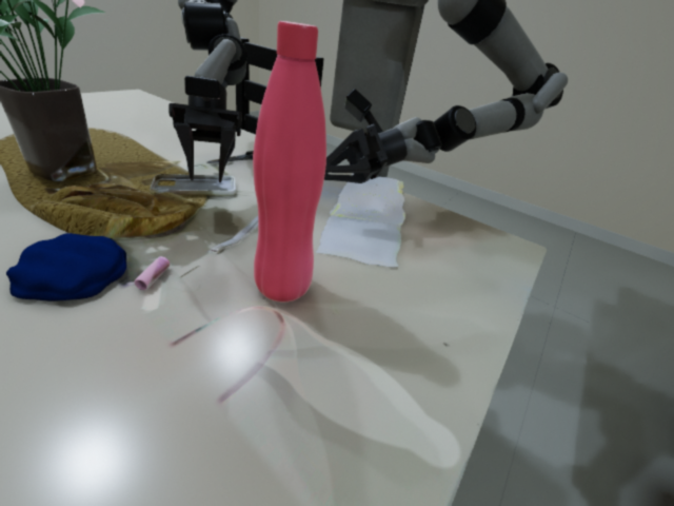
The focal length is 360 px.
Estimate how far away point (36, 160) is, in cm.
61.3
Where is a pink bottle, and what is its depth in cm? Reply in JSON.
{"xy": [292, 149], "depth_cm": 33.9}
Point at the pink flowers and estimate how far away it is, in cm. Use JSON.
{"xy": [66, 30], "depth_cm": 56.4}
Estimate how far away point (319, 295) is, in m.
0.47
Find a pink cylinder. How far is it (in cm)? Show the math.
Position in the image: (160, 266)
Endpoints: (137, 287), (166, 259)
Apparent span = √((166 - 137)² + (287 - 259)²) = 40 px
Actual span ≈ 4.9 cm
Distance = focal length · actual span / apparent span = 360 · 4.9 / 40 = 44.1 cm
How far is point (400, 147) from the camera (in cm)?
59.1
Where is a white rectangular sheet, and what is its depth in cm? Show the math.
Position in the image: (362, 207)
Endpoints: (330, 214), (402, 224)
Apparent span = √((402 - 330)² + (224 - 214)²) = 73 px
Actual span ≈ 13.4 cm
Distance = focal length · actual span / apparent span = 360 · 13.4 / 73 = 66.1 cm
